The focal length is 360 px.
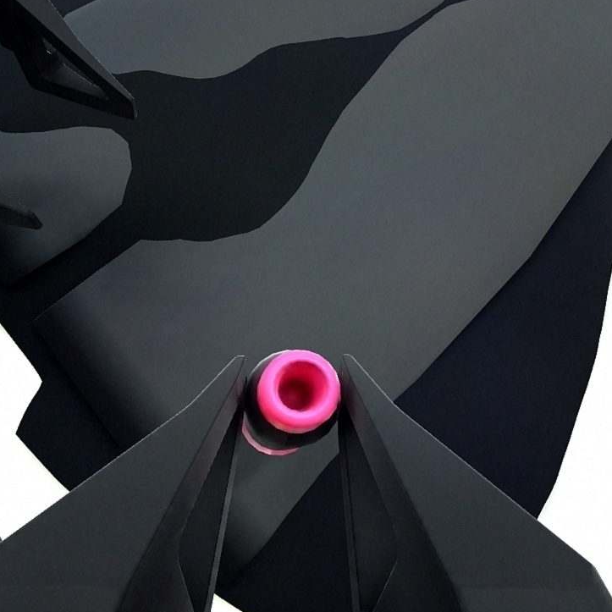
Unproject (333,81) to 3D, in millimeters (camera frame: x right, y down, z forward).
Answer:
(27, -228, 364)

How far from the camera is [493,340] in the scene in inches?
11.91

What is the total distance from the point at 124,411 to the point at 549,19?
58.0 centimetres

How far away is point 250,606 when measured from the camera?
0.789 feet

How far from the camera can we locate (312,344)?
281 millimetres

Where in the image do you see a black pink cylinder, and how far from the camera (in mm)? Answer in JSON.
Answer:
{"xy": [290, 407], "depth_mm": 106}

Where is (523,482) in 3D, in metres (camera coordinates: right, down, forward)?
(0.166, 0.135, 0.273)

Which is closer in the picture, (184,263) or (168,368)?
(168,368)

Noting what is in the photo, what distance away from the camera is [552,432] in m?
0.289

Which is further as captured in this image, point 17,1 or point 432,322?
point 432,322

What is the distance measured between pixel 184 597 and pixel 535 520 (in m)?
0.059

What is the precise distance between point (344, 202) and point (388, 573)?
0.283 metres

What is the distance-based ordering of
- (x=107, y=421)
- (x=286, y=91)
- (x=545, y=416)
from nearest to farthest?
(x=107, y=421) → (x=545, y=416) → (x=286, y=91)

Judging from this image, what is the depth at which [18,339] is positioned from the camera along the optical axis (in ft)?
0.983

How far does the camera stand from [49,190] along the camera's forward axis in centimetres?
31.7

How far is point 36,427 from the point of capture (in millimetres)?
274

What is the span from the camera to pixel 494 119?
13.89 inches

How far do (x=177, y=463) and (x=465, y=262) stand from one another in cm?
30.1
